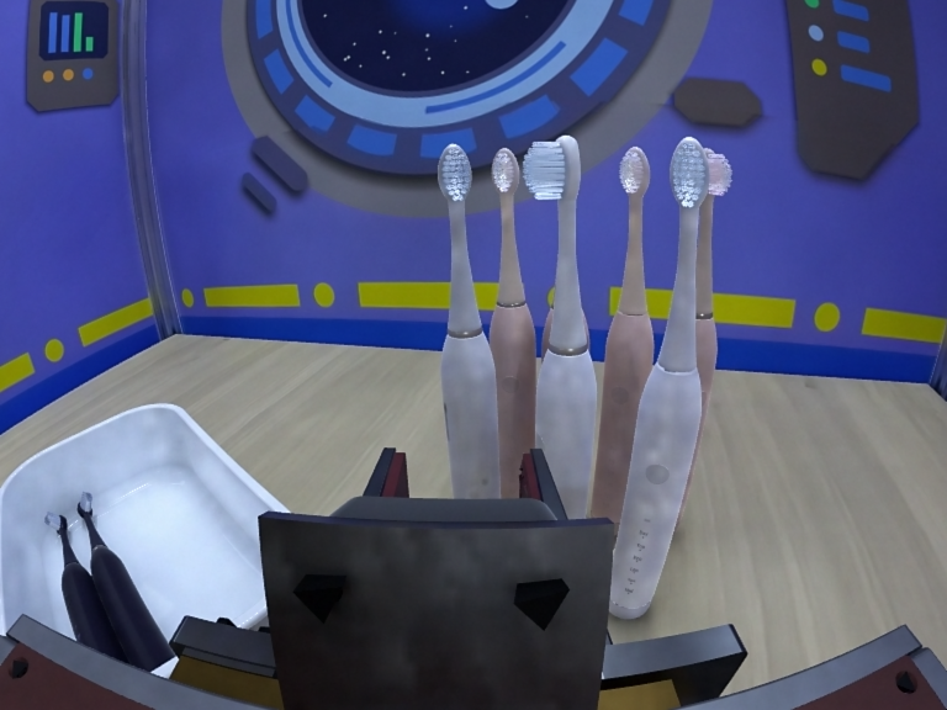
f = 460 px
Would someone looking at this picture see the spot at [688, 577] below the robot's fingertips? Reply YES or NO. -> YES
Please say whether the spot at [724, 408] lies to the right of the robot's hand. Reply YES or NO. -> YES
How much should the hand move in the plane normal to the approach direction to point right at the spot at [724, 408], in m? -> Right 0.226 metres and down 0.083 metres
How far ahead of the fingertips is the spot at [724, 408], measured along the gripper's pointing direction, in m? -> Approximately 0.217 metres
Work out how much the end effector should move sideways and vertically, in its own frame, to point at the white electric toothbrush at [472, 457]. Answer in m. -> Right 0.003 metres and down 0.030 metres
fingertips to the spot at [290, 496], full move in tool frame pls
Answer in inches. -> Left 5.0 inches, down 4.4 inches and forward 5.3 inches
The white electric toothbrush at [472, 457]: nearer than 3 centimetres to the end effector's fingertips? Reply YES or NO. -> NO
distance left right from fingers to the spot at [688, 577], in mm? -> Right 120 millimetres
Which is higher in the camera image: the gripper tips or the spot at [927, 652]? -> The gripper tips
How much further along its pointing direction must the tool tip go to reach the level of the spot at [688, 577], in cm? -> Approximately 4.8 centimetres
